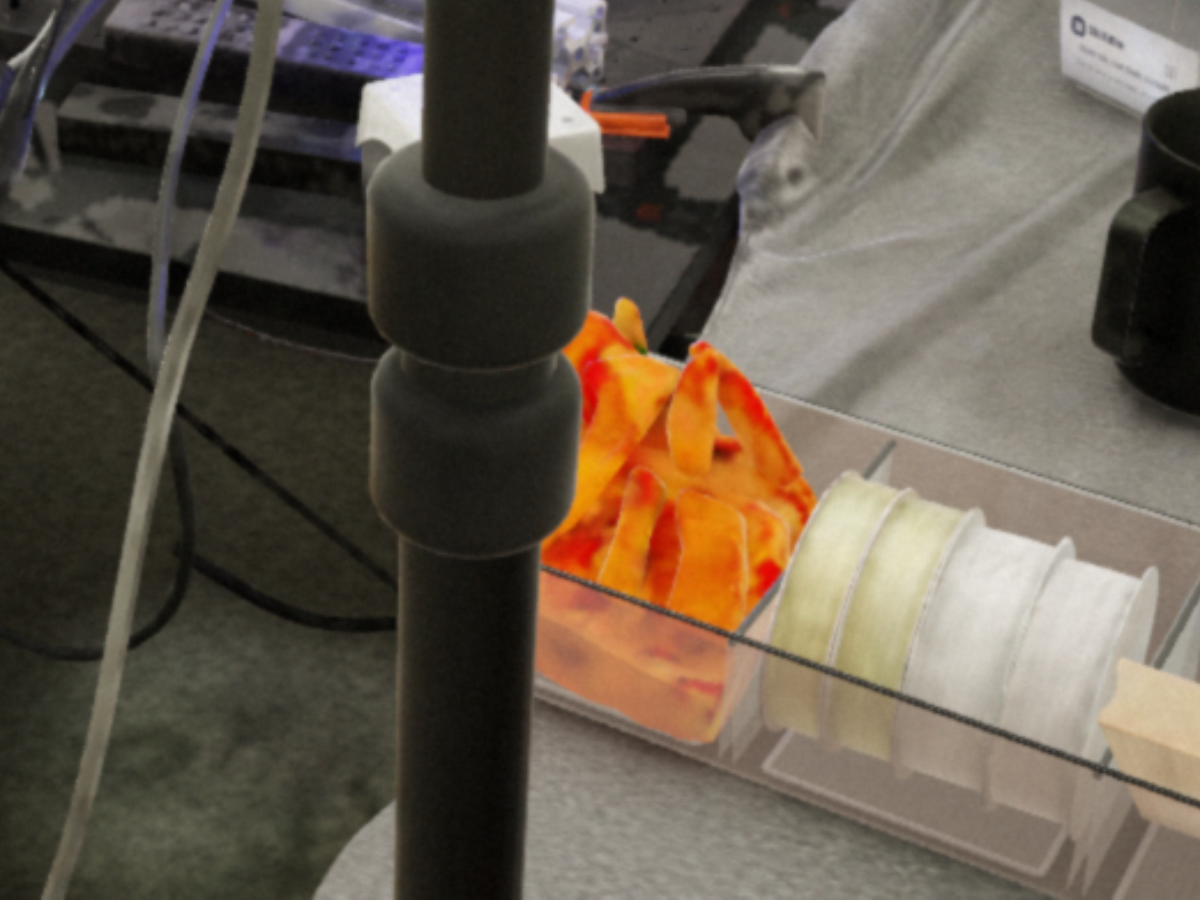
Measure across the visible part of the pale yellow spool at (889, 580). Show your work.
Actual size ≈ 2.2 cm
Endpoints: (859, 567), (927, 598)
Size in pixels = √((927 − 859)² + (598 − 567)²) = 75 px
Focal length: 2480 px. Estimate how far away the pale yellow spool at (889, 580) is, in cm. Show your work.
Depth = focal length × actual size / size in pixels = 2480 × 2.2 / 75 = 72.7 cm
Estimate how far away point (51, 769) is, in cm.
182.3
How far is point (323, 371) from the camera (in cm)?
230.9
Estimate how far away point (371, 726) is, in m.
1.881
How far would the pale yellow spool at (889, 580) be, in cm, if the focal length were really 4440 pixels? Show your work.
Depth = focal length × actual size / size in pixels = 4440 × 2.2 / 75 = 130.2 cm
